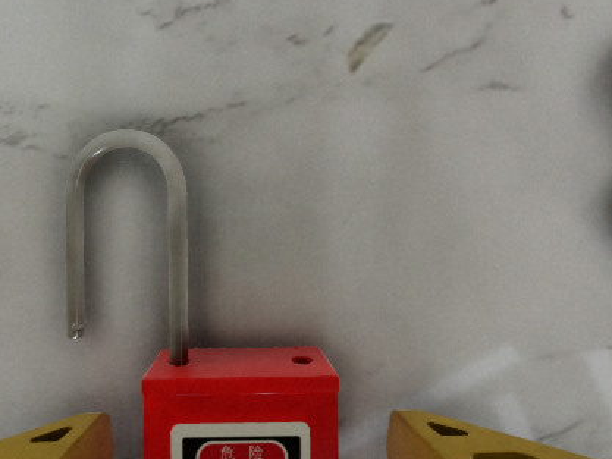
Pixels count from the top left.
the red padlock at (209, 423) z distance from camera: 7.7 centimetres.
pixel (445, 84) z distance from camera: 10.5 centimetres.
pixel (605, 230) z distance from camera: 11.2 centimetres.
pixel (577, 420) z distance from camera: 11.2 centimetres.
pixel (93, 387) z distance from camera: 9.2 centimetres.
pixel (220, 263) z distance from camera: 9.7 centimetres.
